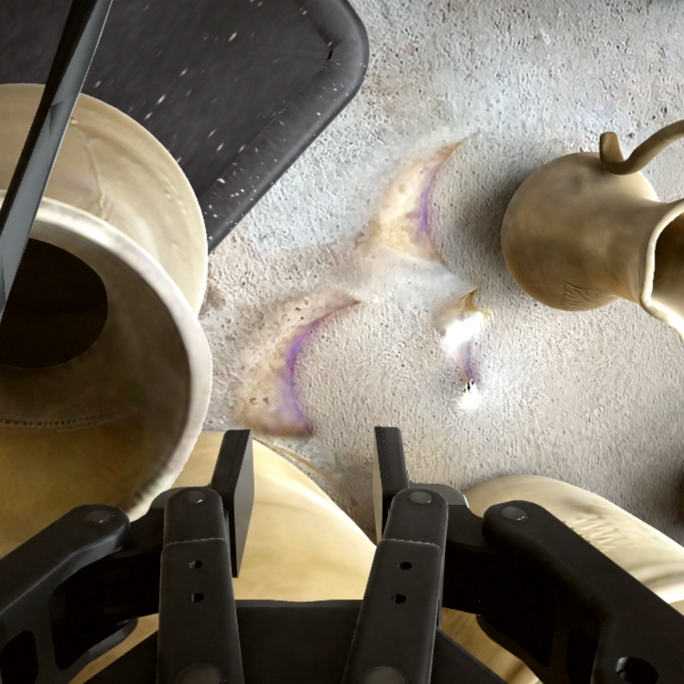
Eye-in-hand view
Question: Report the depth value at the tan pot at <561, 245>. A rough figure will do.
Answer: 72cm, roughly.

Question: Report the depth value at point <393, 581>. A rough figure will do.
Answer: 12cm, roughly.

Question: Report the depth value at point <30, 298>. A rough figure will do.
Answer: 43cm, roughly.

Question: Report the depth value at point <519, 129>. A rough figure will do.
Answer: 80cm, roughly.

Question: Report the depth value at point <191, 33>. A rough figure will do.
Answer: 43cm, roughly.

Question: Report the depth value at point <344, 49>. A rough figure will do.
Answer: 45cm, roughly.

